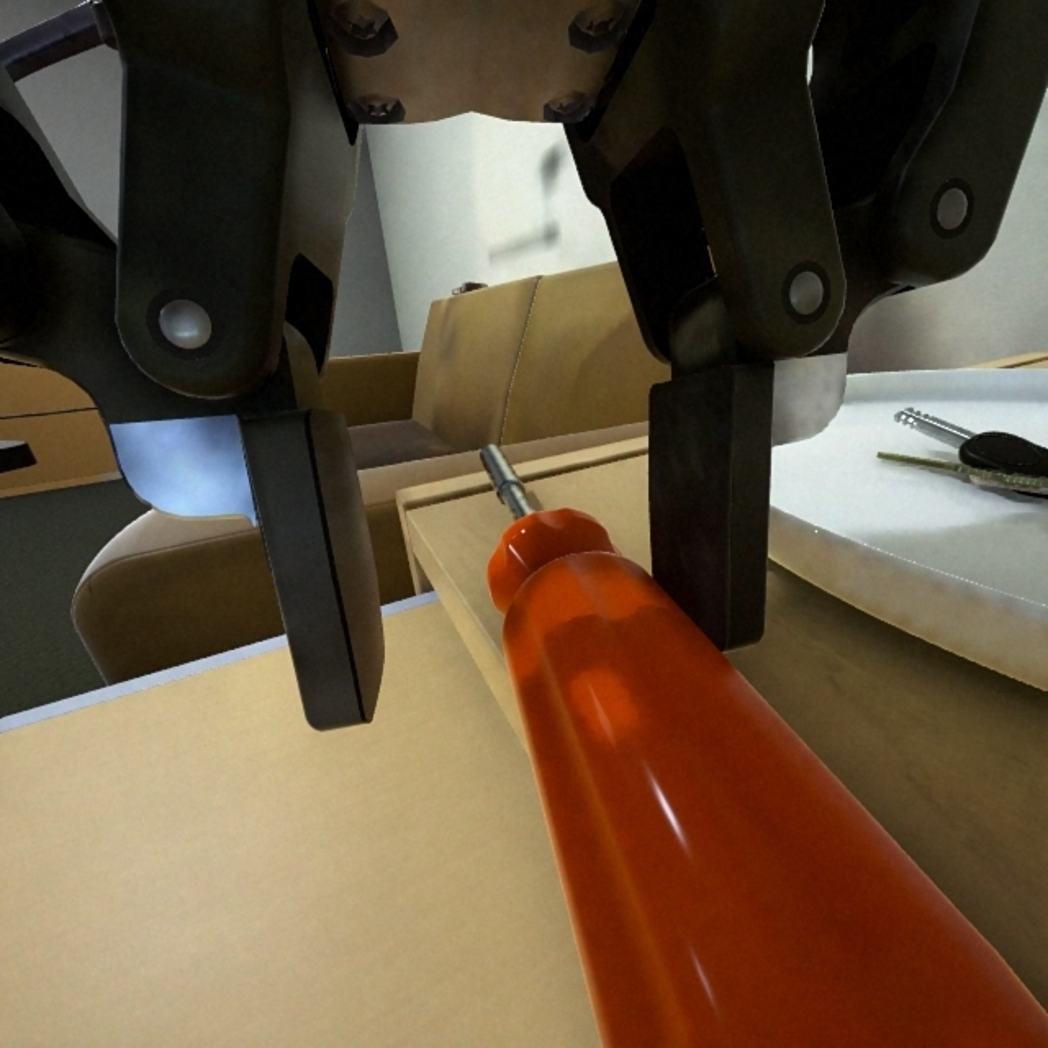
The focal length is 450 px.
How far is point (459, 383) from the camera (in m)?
1.304
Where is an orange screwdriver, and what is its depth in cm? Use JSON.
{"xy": [785, 927], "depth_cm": 2.9}
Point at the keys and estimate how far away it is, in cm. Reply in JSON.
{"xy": [994, 469], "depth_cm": 14.0}
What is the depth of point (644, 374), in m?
0.617
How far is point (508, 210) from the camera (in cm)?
152.1
